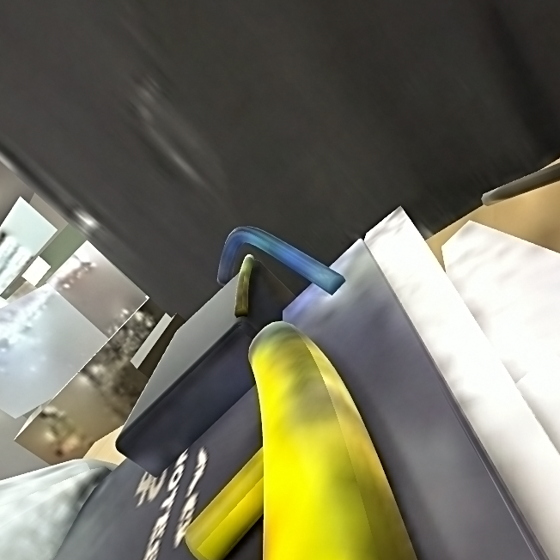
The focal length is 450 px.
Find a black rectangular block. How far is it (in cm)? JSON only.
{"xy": [203, 374], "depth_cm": 16.6}
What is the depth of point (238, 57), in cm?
89.9
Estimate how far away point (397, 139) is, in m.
0.904
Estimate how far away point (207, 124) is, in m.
1.009
